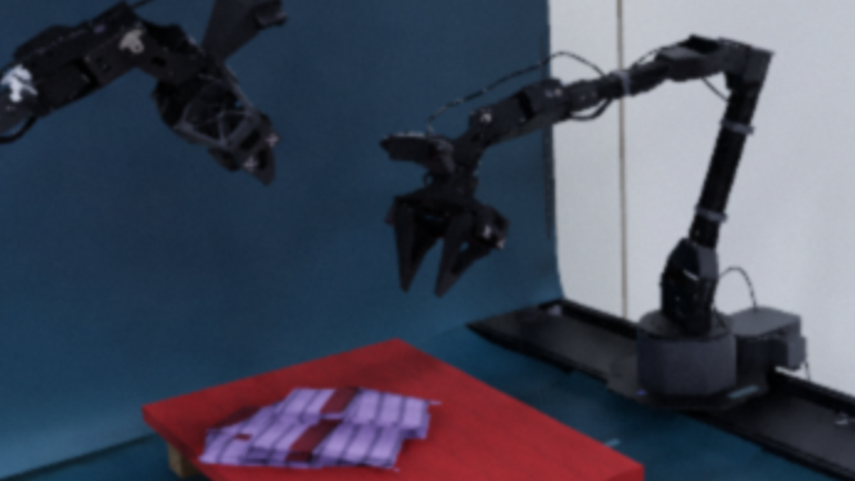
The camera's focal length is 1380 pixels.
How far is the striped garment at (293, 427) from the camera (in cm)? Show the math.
Actual size ≈ 25.2 cm
Endpoints: (210, 427), (428, 427)
Apparent size = 428 - 210 = 218 px
Distance = focal length × actual size / apparent size = 1380 × 25.2 / 218 = 159.5 cm
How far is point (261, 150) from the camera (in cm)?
129.4
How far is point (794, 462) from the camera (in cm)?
162.2
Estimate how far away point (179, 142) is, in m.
1.774
